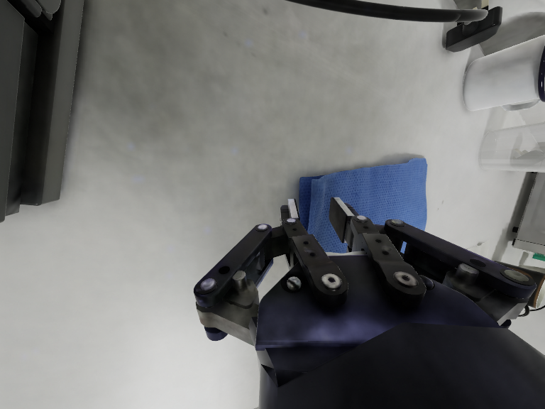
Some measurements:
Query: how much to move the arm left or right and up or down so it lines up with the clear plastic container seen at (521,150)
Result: Correction is 0.402 meters right and 0.022 meters up.
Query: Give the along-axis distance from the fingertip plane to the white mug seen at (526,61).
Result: Around 0.165 meters to go.
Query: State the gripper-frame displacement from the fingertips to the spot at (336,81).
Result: Looks like 0.031 meters right, 0.108 meters up and 0.087 meters forward.
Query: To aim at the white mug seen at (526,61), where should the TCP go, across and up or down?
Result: Shift 0.304 meters right and 0.142 meters up.
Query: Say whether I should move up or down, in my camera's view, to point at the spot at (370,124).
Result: Shift up, then it points at the spot at (370,124).
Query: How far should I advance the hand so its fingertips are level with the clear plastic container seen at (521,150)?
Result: About 0.201 meters.
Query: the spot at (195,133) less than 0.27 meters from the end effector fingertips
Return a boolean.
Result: True
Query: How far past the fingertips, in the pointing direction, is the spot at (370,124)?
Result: Around 0.105 meters to go.
